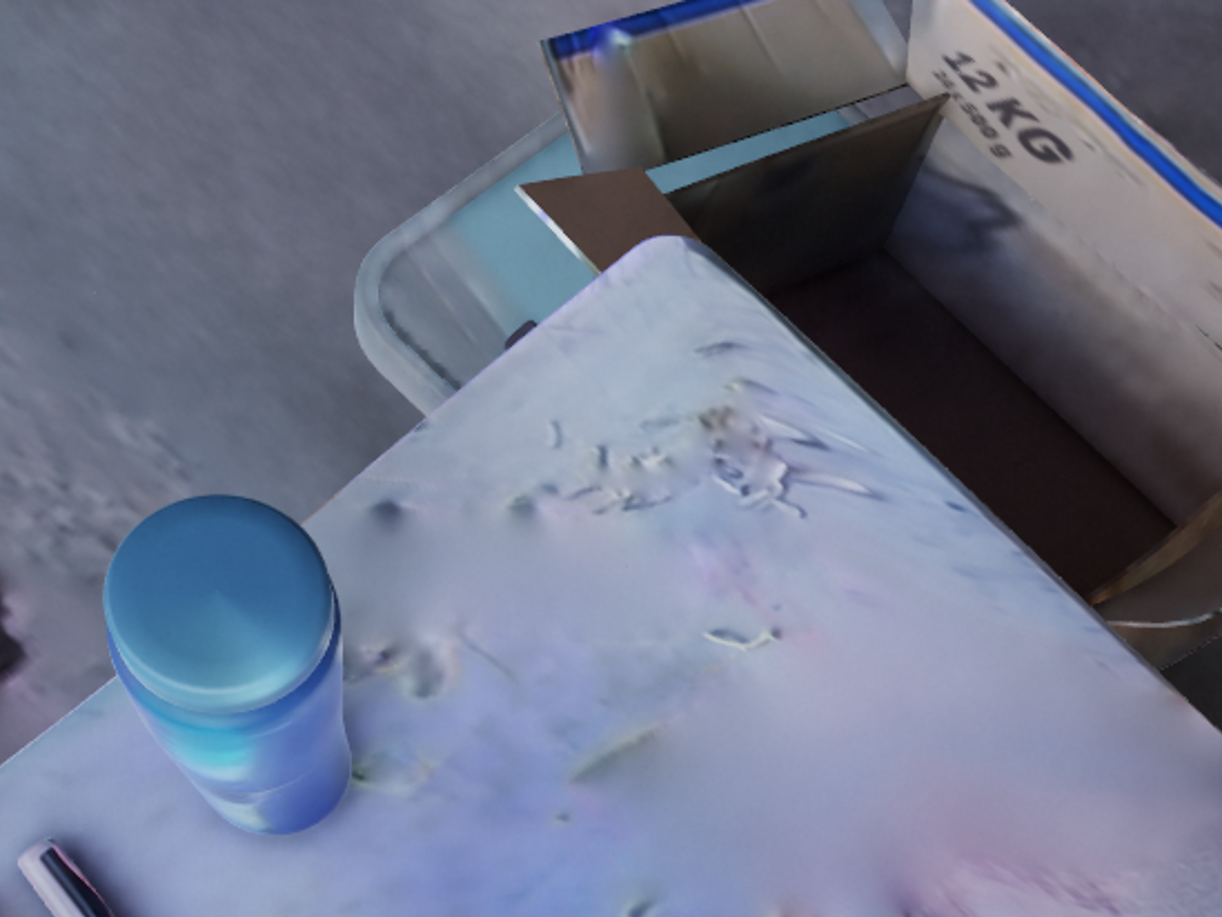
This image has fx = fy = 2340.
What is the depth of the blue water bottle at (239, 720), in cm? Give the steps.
True span ≈ 8.1 cm
Edge pixels: (156, 739), (342, 699)
Span in pixels = √((342 − 156)² + (739 − 699)²) = 190 px
Distance = focal length × true span / span in pixels = 2340 × 8.1 / 190 = 99.8 cm
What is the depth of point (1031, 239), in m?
1.673
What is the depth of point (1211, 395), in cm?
162.4
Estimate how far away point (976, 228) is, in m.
1.713
